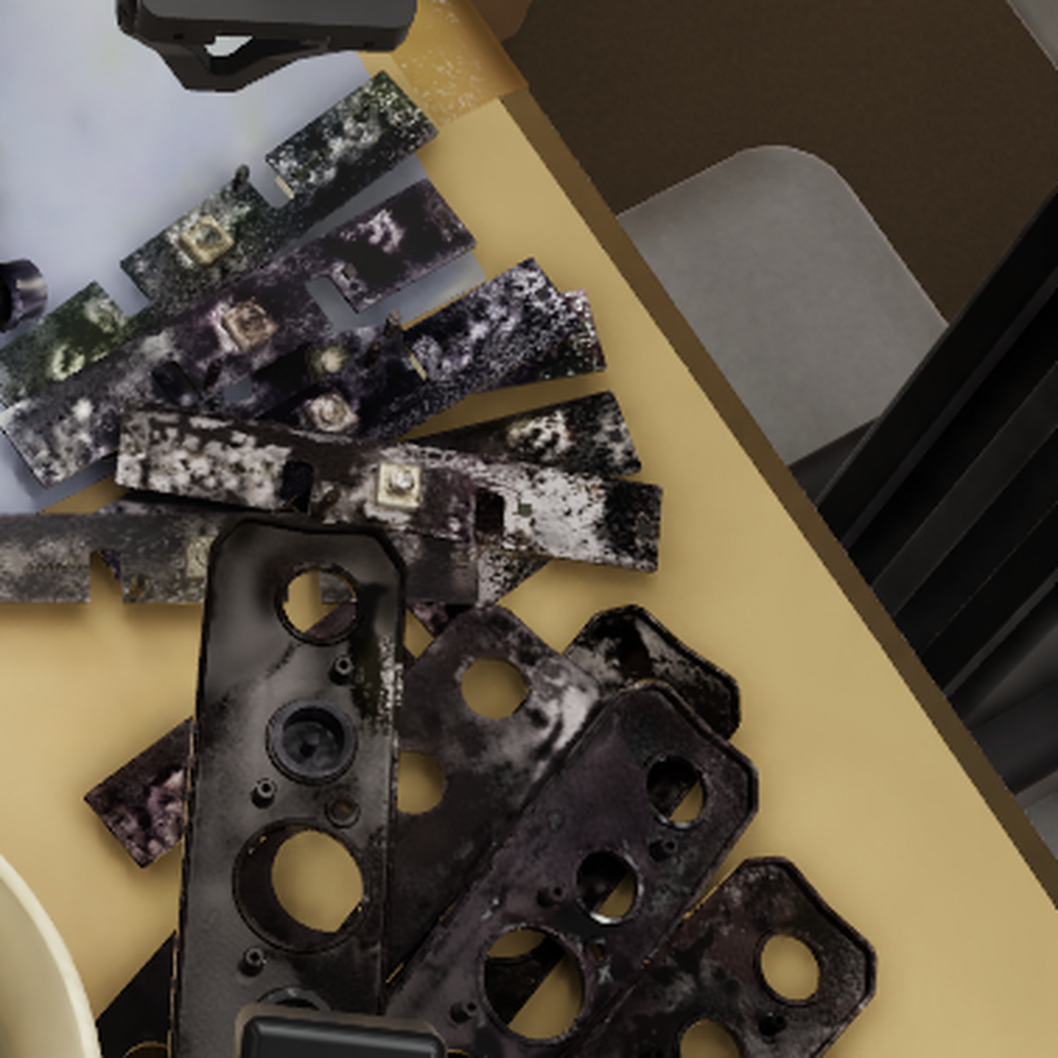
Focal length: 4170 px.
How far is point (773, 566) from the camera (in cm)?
116.7
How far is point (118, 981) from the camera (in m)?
1.101
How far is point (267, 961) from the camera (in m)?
0.997
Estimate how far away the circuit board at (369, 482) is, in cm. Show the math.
Physical size ~ 15.2 cm
Opposite edges: (120, 441), (659, 530)
Size in pixels = sqrt((659 - 120)**2 + (530 - 441)**2) = 546 px
Distance = focal length * physical size / size in pixels = 4170 * 15.2 / 546 = 116.1 cm
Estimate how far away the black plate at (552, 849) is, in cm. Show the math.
Physical size ~ 5.1 cm
Opposite edges: (506, 833), (657, 949)
Size in pixels = sqrt((657 - 506)**2 + (949 - 833)**2) = 190 px
Distance = focal length * physical size / size in pixels = 4170 * 5.1 / 190 = 111.9 cm
